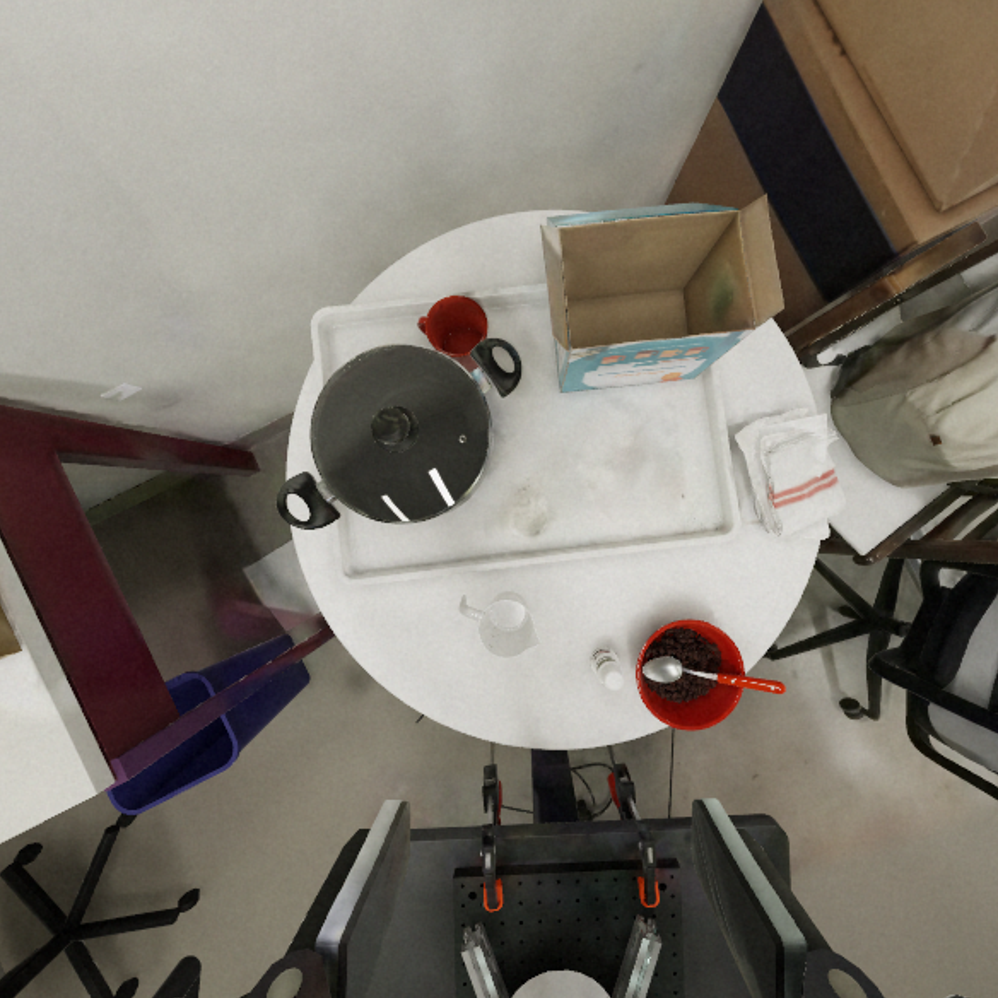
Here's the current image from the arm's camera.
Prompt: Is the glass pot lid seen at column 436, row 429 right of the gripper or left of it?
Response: left

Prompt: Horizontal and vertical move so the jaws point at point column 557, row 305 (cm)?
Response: right by 2.9, then up by 33.4

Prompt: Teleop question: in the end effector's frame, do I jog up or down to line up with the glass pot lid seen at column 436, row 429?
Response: up

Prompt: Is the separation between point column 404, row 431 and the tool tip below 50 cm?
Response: Yes.

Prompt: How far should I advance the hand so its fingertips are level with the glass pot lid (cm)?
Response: 33.6

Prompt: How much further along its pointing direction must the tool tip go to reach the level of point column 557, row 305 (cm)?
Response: 29.7

